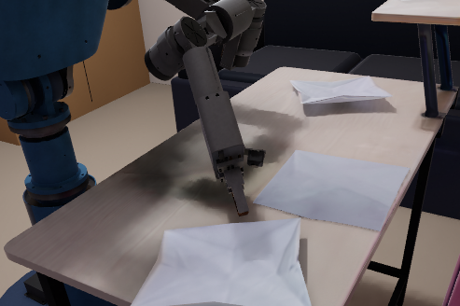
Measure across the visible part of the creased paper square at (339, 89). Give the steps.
Actual size ≈ 19.5 cm
Opposite edges: (298, 92), (380, 87)
Size in the image = √((380 − 298)² + (92 − 87)²) = 82 px
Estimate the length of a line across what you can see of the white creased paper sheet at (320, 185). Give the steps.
Actual size ≈ 20.6 cm
Opposite edges: (273, 177), (394, 199)
Size in the image = √((394 − 273)² + (199 − 177)²) = 123 px
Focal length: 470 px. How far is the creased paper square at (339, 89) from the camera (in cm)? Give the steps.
Distance from the camera = focal length × actual size ÷ size in the image = 470 × 19.5 ÷ 82 = 111.8 cm
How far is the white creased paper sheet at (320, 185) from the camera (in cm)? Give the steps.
Distance from the camera = focal length × actual size ÷ size in the image = 470 × 20.6 ÷ 123 = 78.7 cm
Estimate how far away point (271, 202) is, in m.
0.761
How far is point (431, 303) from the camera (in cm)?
155.8
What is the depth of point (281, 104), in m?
1.137
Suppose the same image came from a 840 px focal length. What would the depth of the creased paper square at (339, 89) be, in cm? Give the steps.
Distance from the camera = focal length × actual size ÷ size in the image = 840 × 19.5 ÷ 82 = 199.8 cm
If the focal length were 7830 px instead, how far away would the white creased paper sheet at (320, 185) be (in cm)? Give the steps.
Distance from the camera = focal length × actual size ÷ size in the image = 7830 × 20.6 ÷ 123 = 1311.4 cm
